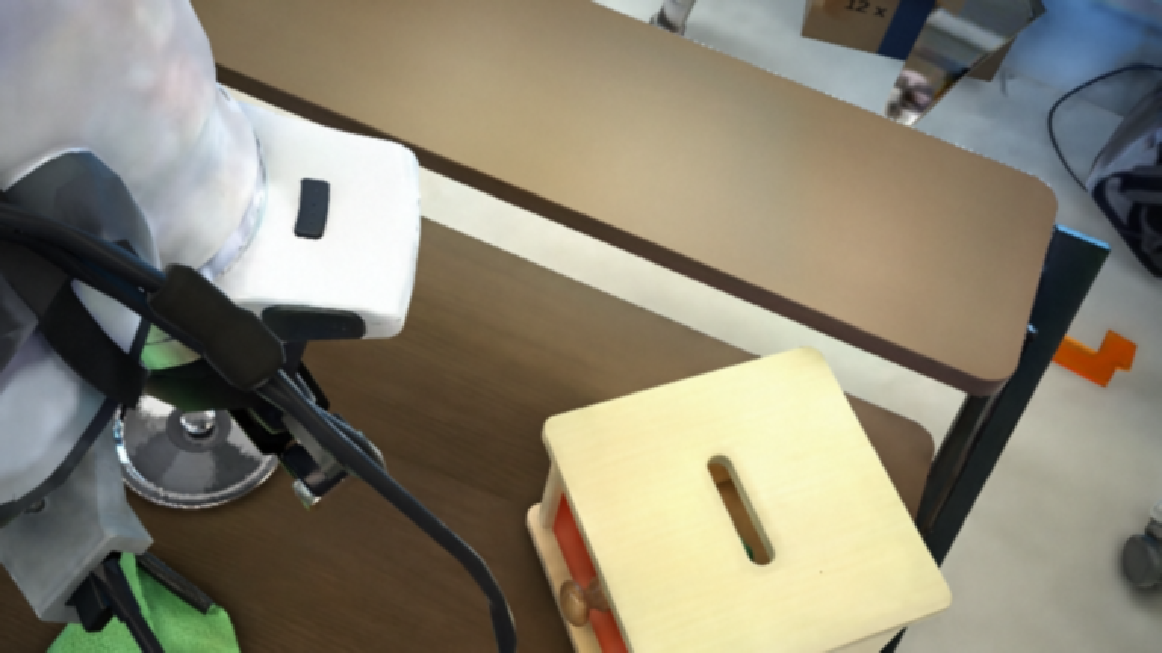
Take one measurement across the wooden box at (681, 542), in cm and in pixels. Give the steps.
Physical size: about 18.7 cm
Edges: (547, 580), (892, 484)
Size in the image = sqrt((892 - 547)^2 + (580 - 484)^2) = 358 px
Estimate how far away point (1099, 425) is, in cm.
164.0
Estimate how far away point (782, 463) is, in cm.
62.0
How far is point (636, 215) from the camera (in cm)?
66.9
